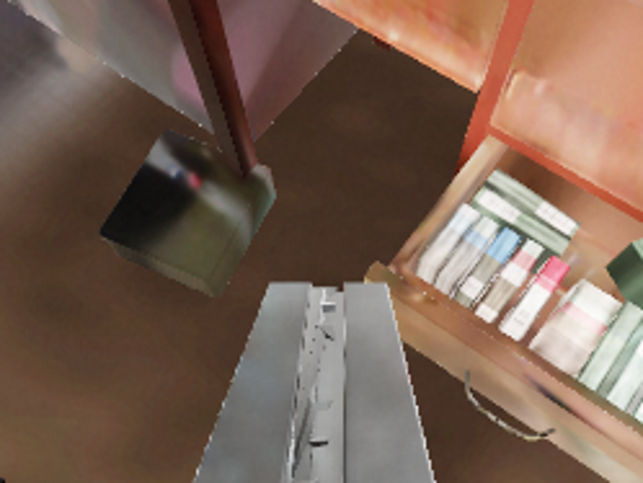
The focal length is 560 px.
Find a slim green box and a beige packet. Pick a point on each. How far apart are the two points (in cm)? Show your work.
Slim green box: at (626, 269), depth ≈ 52.5 cm
Beige packet: at (566, 342), depth ≈ 47.9 cm
Offset in the image plane ≈ 9.8 cm
Depth offset = 52.5 − 47.9 = 4.6 cm
Total distance = √(offset in the image plane² + depth offset²) = √(9.8² + 4.6²) = 10.8 cm
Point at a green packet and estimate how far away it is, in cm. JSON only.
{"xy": [528, 226], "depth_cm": 51.2}
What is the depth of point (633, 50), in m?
0.36
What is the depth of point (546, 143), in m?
0.48
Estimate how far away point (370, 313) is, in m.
0.08
